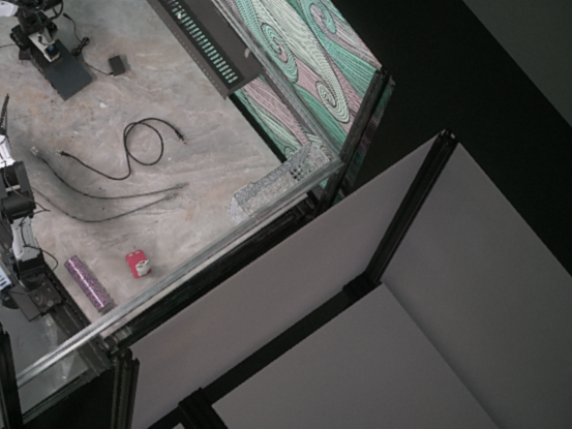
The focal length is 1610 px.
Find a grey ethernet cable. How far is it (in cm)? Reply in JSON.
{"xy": [186, 183], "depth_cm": 447.2}
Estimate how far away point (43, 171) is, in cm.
447.4
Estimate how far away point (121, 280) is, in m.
4.373
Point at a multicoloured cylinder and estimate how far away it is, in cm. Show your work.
Pixel: (77, 269)
Edge pixels: (69, 258), (106, 309)
Span in the image = √((106 - 69)² + (309 - 258)²) = 63 px
True span ≈ 17.0 cm
Distance = focal length · true span / span in the image = 1610 · 17.0 / 63 = 434.4 cm
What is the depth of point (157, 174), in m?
4.489
